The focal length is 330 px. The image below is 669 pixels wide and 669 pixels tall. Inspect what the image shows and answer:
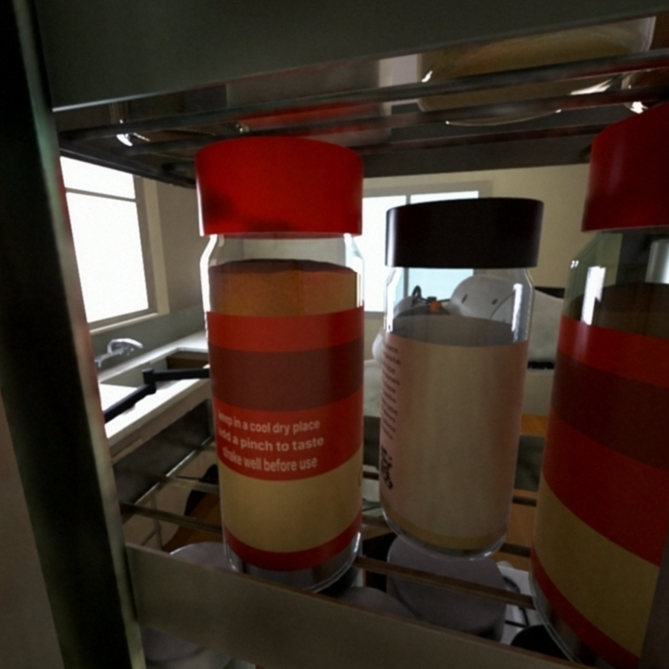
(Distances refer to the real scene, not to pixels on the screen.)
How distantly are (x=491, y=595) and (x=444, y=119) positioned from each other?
0.415 feet

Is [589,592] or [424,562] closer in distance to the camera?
[589,592]

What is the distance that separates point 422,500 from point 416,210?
81 millimetres

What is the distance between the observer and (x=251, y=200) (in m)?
0.07

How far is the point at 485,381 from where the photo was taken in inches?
3.40

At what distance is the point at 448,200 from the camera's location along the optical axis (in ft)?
0.25

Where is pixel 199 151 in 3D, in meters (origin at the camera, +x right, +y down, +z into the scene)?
(-0.030, -0.040, 0.070)

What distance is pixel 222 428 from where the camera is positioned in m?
0.08

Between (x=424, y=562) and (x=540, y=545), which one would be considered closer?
(x=540, y=545)

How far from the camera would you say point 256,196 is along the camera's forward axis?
2.58 inches

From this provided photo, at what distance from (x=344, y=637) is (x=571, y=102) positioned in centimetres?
13.0

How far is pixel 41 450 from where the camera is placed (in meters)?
0.08

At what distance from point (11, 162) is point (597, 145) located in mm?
115

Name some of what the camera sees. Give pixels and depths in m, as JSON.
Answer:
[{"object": "red lid spice bottle", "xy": [297, 304], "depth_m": 0.071}]

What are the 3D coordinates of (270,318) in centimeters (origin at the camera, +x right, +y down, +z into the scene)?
(-1.4, -0.4, 7.1)

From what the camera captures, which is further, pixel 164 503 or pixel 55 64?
pixel 164 503

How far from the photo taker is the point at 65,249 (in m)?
0.07

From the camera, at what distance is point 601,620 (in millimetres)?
70
